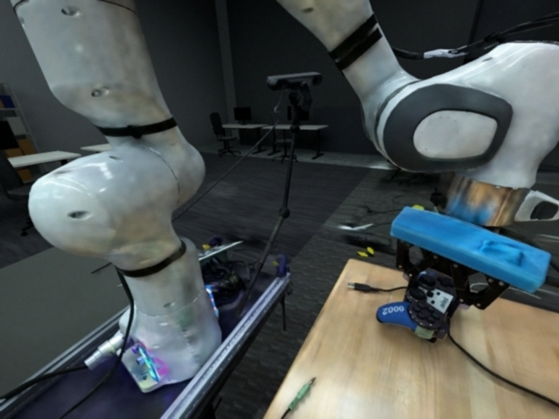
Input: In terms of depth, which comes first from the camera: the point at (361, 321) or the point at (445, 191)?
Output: the point at (445, 191)
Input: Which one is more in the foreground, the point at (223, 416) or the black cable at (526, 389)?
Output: the black cable at (526, 389)
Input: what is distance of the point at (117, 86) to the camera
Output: 255 mm
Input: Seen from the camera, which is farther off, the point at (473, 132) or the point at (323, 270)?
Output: the point at (323, 270)
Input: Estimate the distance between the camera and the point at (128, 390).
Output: 414 mm
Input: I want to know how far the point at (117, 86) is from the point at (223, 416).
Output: 1374 mm
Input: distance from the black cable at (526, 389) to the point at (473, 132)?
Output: 318 mm
